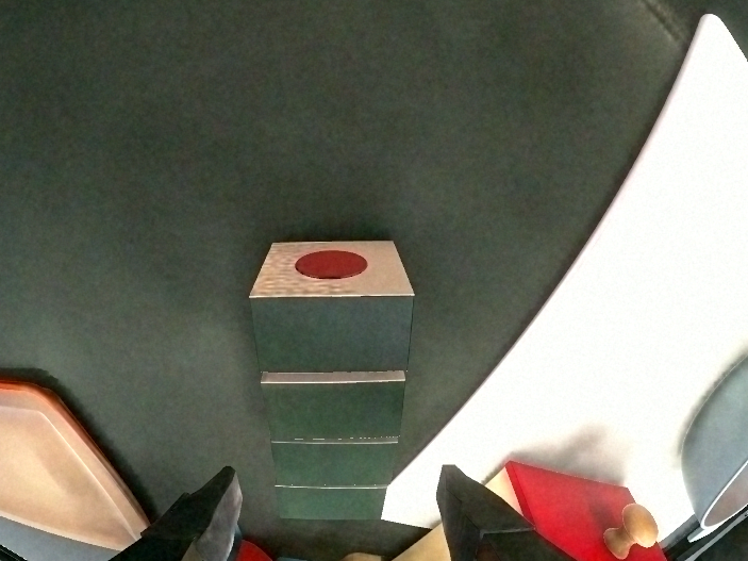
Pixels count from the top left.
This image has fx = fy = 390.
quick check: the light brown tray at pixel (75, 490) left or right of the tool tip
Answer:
left
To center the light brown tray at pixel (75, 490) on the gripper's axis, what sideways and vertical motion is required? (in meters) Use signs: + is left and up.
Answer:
(0.158, -0.100)
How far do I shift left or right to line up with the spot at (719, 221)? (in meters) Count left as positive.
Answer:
-0.156
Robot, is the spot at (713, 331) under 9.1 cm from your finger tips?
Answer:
no
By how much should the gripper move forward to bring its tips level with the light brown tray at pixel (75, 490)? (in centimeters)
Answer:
4.0
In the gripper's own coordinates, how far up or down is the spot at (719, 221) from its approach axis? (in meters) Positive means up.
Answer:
0.064
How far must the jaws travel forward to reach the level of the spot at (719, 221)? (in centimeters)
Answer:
4.4
